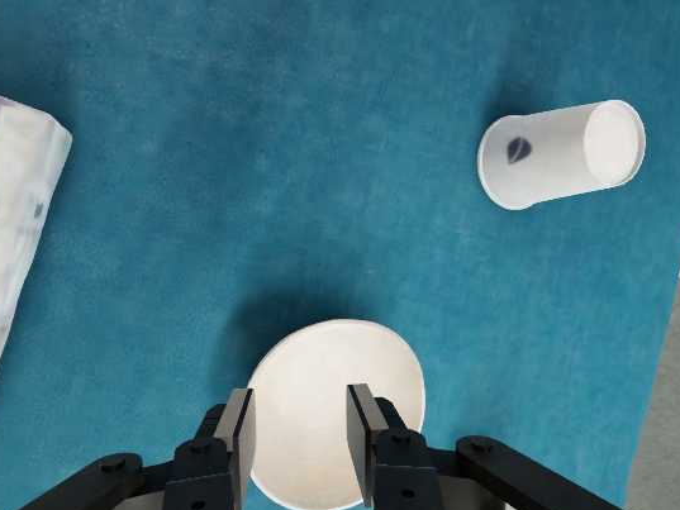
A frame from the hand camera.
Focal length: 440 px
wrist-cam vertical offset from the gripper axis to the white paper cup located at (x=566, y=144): Up by 113 mm.
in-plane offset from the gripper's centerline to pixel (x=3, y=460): Left by 171 mm, down by 71 mm.
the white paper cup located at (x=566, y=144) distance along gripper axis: 133 mm.
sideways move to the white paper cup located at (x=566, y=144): Right by 168 mm.
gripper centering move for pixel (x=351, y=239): Right by 38 mm, up by 53 mm.
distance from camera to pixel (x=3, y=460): 257 mm.
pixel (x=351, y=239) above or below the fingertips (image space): Above.
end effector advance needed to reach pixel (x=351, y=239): 174 mm.
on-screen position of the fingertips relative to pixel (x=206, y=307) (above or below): Below.
